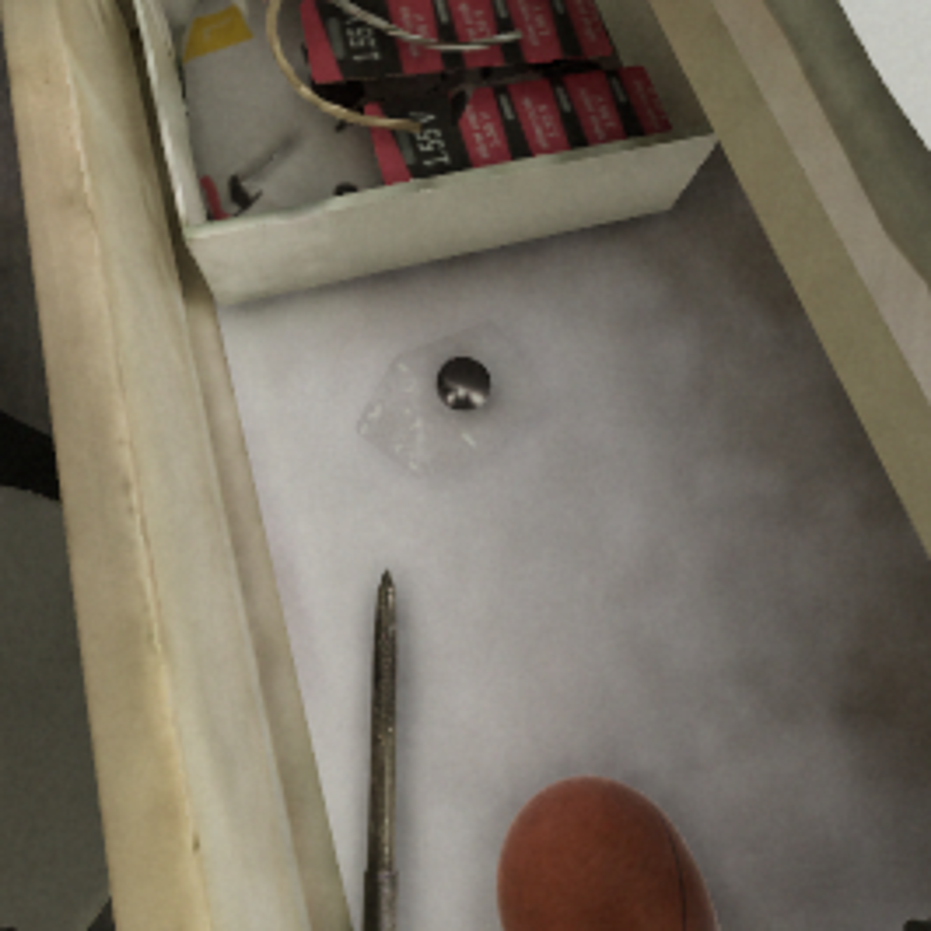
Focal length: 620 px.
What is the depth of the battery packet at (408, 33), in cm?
26.9
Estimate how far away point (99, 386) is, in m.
0.156
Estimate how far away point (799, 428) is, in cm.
27.4
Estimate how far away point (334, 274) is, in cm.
27.2
